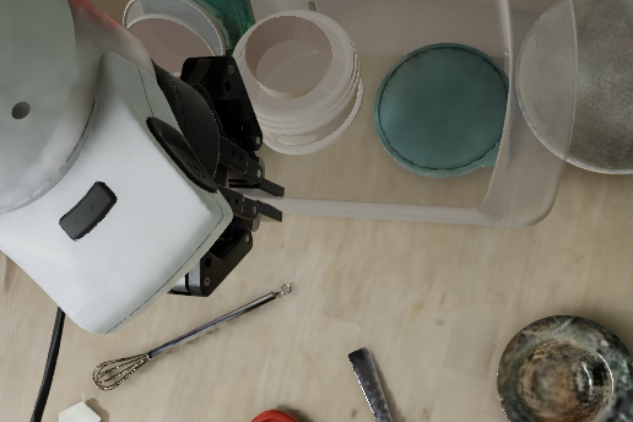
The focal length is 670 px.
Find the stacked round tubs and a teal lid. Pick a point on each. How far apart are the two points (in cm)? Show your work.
Stacked round tubs: at (295, 106), depth ≈ 48.2 cm
Teal lid: at (455, 112), depth ≈ 52.6 cm
Gap across the image ≈ 12.4 cm
Depth gap = 52.6 − 48.2 = 4.4 cm
Straight-line distance = √(gap across the image² + depth gap²) = √(12.4² + 4.4²) = 13.2 cm
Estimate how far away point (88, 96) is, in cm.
21.4
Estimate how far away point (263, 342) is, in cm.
52.8
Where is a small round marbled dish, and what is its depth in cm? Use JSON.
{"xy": [553, 373], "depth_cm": 48.9}
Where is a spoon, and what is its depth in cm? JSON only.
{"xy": [374, 389], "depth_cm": 50.3}
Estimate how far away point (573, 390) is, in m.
0.485
